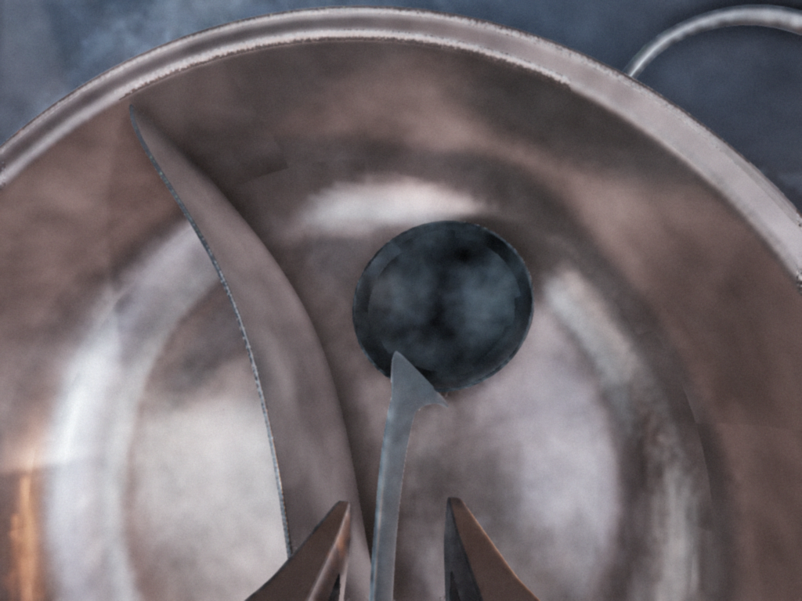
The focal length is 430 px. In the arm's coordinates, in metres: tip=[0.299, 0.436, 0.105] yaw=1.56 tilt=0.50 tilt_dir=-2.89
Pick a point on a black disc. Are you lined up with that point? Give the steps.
Black disc: pixel (416, 307)
Going straight down, the gripper lands at: (425, 464)
Error right in the image ≈ -0.006 m
Error up in the image ≈ 0.063 m
Image right, in the arm's axes = (cos(yaw), sin(yaw)) = (cos(1.56), sin(1.56)) = (0.011, 1.000)
Image up, in the arm's axes = (-sin(yaw), cos(yaw)) = (-1.000, 0.011)
Move = error right * image right + error up * image up = -0.006 * (0.011, 1.000) + 0.063 * (-1.000, 0.011) = (-0.063, -0.005) m
New position = tip + move = (0.299, 0.436) + (-0.063, -0.005) = (0.236, 0.431) m
Distance to move = sqrt((-0.063)^2 + (-0.005)^2) = 0.063 m
Lined up (within 0.02 m)? 0.063 >= 0.02, so no
